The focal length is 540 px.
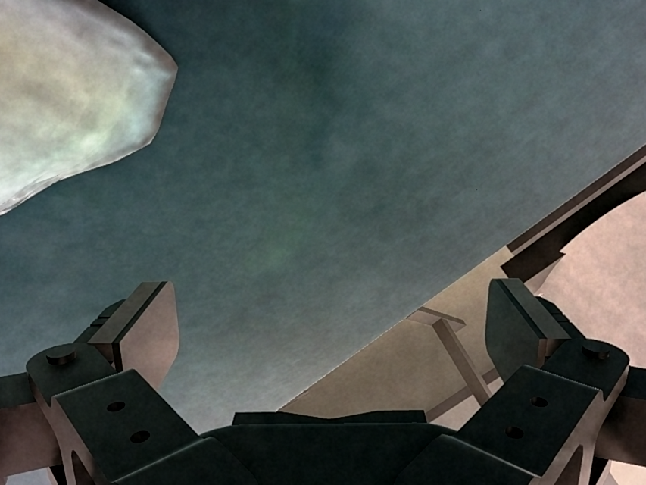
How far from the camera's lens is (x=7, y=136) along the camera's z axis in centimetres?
16.3

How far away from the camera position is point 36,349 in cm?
27.7

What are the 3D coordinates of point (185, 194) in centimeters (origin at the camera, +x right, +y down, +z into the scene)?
(-5.9, -2.1, 23.4)

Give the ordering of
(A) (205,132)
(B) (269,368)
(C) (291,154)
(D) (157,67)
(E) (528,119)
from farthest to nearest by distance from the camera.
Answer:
(B) (269,368) → (E) (528,119) → (C) (291,154) → (A) (205,132) → (D) (157,67)

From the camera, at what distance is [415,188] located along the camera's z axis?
0.997 ft

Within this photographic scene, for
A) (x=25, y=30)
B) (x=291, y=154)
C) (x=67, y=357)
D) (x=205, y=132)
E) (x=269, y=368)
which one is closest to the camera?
(x=67, y=357)

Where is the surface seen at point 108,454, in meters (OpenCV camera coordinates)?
(-0.027, 0.027, 0.070)

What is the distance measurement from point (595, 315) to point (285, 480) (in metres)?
0.419

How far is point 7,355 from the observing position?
27.1cm

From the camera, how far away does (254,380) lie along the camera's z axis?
0.425 meters

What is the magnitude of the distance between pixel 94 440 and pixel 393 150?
0.219 m

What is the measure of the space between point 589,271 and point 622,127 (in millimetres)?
122

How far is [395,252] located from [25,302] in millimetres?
211

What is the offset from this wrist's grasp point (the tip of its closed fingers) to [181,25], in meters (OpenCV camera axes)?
(-0.048, -0.086, 0.020)

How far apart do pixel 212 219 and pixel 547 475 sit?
8.19 inches

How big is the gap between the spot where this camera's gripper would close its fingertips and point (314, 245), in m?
0.155

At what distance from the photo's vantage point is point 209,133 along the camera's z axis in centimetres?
21.3

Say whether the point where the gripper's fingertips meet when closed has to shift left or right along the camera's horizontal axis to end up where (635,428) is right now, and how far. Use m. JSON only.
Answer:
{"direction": "right", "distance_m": 0.054}

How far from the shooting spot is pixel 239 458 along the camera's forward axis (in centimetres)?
7.7

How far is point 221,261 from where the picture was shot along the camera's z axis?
11.13 inches

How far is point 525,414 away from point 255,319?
0.925 feet

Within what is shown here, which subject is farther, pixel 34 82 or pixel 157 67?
pixel 157 67

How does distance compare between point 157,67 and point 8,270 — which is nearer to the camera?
point 157,67

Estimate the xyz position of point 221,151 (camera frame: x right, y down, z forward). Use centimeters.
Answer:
(-4.1, -3.7, 22.3)

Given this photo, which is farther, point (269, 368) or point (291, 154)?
point (269, 368)

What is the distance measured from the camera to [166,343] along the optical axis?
0.141 m

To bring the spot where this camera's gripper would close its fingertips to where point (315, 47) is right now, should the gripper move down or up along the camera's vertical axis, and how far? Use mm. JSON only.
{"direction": "up", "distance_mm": 90}
